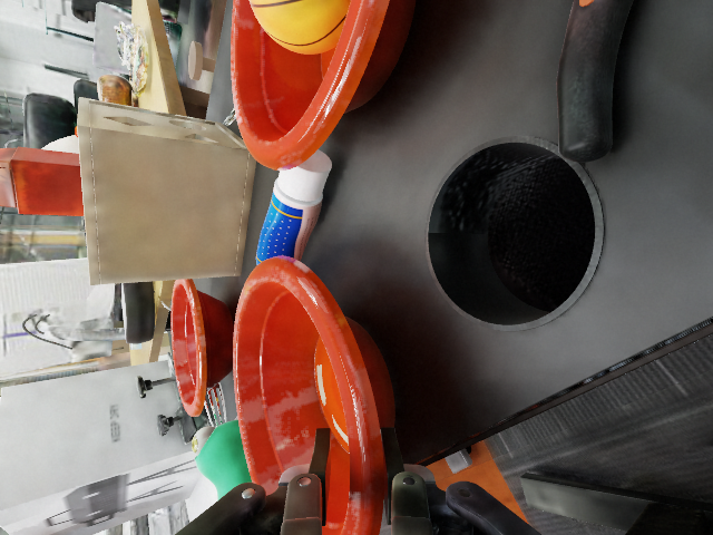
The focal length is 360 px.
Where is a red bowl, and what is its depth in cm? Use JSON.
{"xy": [208, 332], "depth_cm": 40.1}
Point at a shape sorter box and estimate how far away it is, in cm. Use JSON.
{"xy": [168, 175], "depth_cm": 31.8}
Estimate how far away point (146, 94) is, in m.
0.818
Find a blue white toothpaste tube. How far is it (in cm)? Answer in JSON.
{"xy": [298, 224], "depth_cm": 24.6}
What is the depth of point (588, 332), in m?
0.120
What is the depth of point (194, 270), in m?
0.375
